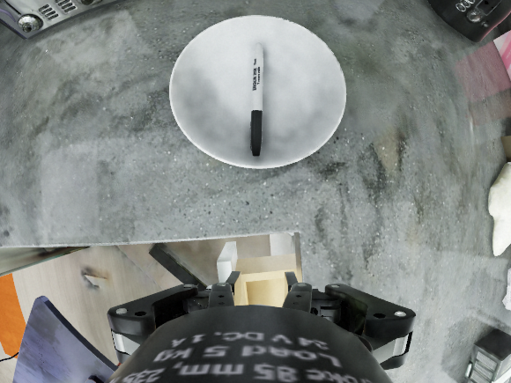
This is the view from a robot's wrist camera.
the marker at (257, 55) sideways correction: 0.8 centimetres left.
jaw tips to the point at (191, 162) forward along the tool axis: 8.5 centimetres.
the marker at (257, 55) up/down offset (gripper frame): 23.1 centimetres up.
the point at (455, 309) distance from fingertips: 37.2 centimetres.
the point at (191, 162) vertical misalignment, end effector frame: 11.2 centimetres up.
